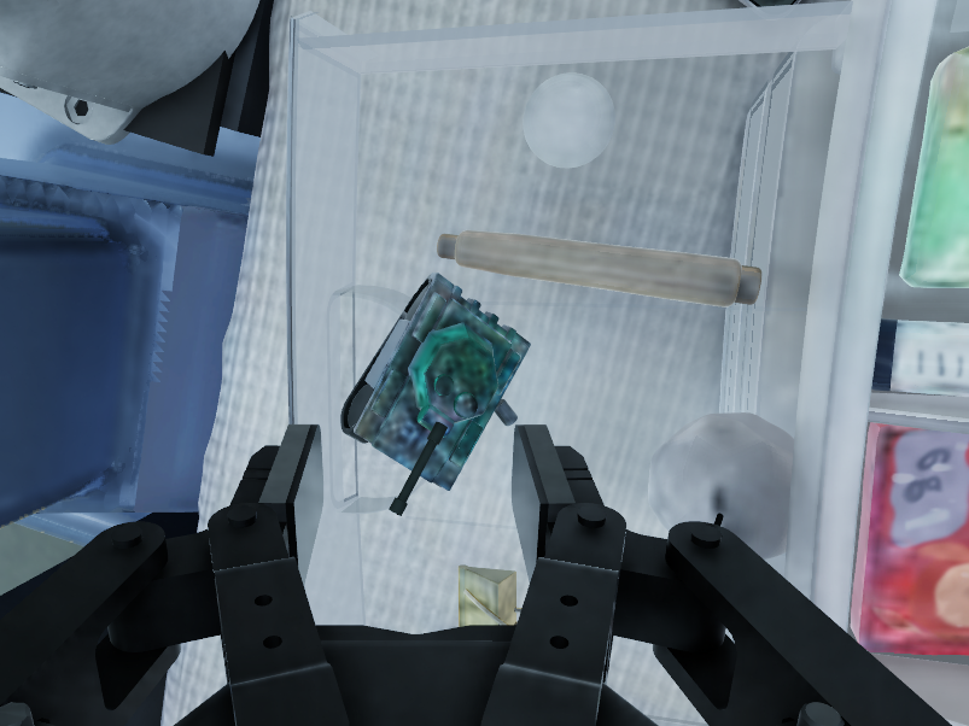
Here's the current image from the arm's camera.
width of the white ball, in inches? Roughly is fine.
approximately 1 inch
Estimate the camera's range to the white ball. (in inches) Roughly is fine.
approximately 8 inches
